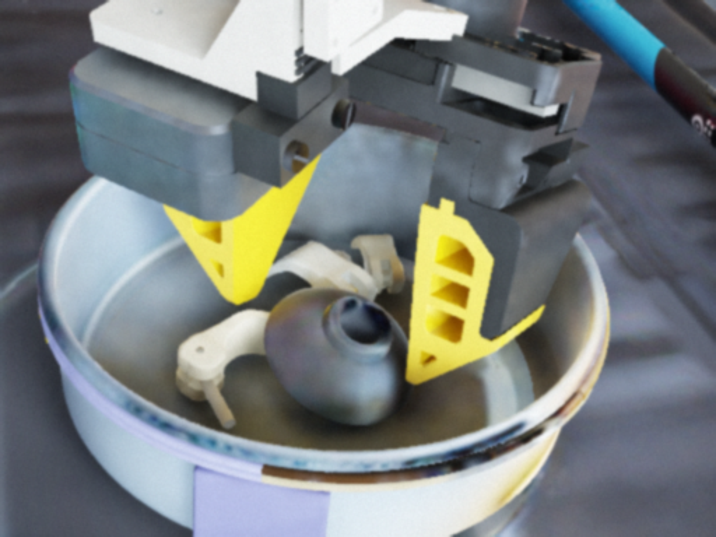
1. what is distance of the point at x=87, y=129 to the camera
~0.227 m.
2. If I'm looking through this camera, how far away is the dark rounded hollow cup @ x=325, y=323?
~0.307 m.
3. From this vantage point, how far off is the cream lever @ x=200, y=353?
~0.305 m.
